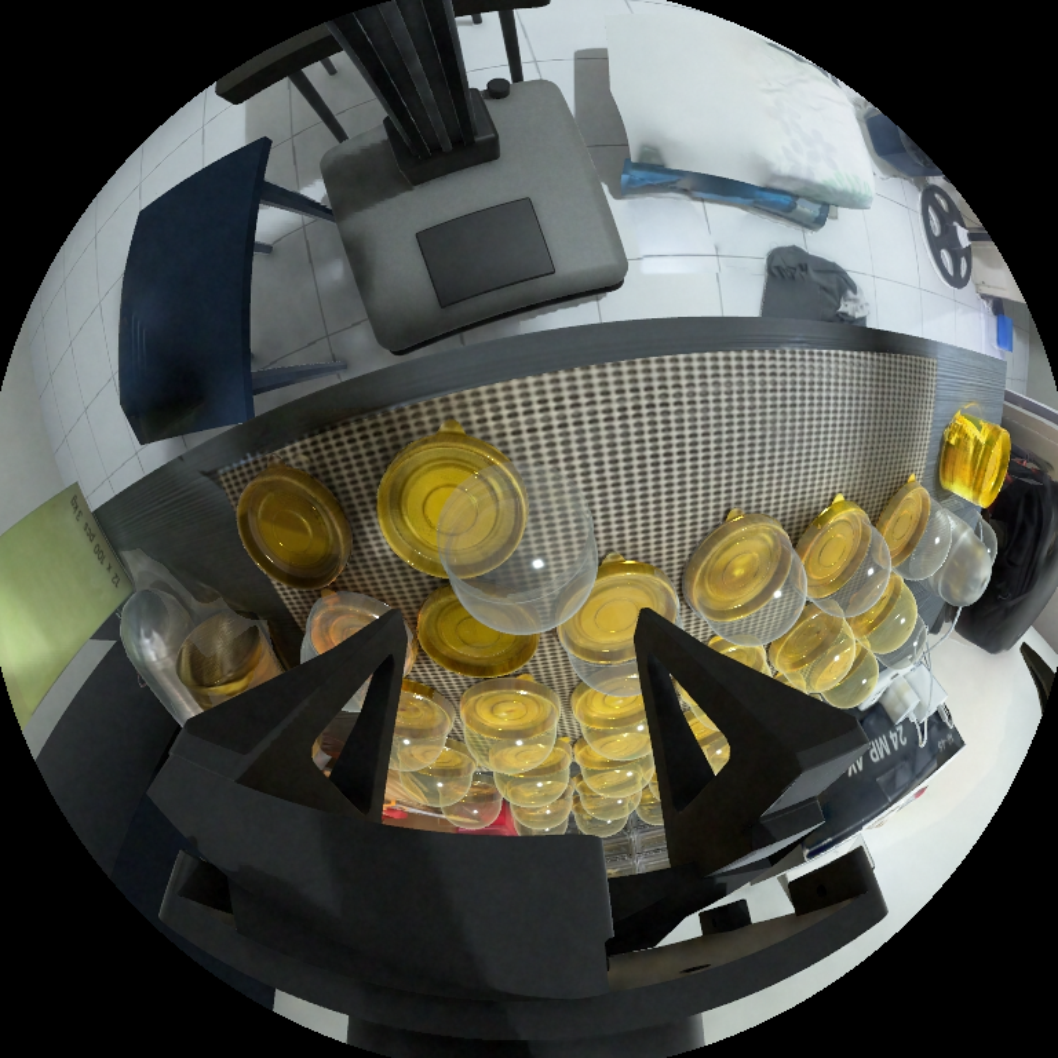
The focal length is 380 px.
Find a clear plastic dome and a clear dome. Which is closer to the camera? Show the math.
Clear plastic dome: at (518, 540), depth ≈ 12.3 cm
Clear dome: at (504, 717), depth ≈ 20.2 cm
Depths: 12.3 < 20.2
Answer: clear plastic dome
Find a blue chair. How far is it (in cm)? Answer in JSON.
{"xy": [204, 303], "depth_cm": 31.0}
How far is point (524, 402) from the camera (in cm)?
14.7
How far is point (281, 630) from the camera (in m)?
0.21
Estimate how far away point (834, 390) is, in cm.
14.2
